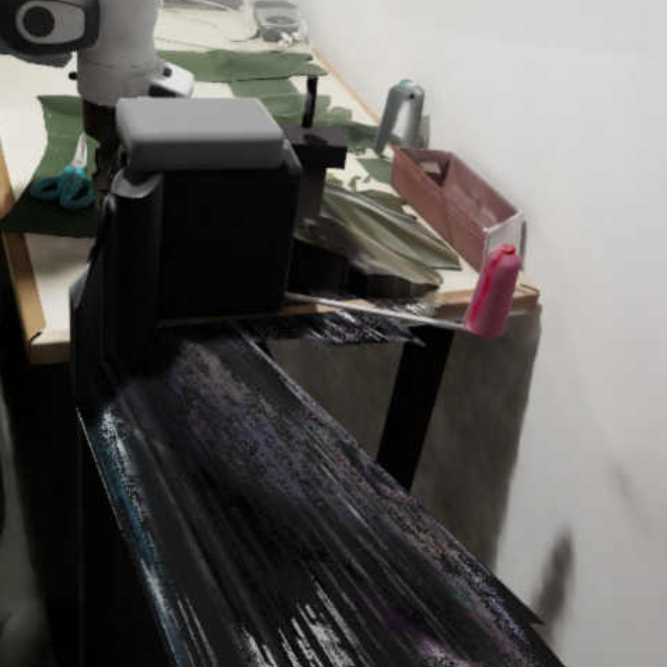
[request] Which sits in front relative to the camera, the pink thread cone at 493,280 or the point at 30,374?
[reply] The pink thread cone at 493,280
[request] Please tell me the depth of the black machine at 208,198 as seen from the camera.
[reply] 38.8 in
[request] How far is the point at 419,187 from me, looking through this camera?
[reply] 52.0 in
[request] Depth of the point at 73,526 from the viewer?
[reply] 69.7 in
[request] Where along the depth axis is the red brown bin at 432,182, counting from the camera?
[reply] 50.7 in
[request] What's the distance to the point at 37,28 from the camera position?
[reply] 38.5 in
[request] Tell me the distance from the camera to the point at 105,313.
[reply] 38.6 in
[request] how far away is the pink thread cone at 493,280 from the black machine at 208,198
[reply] 12.2 in
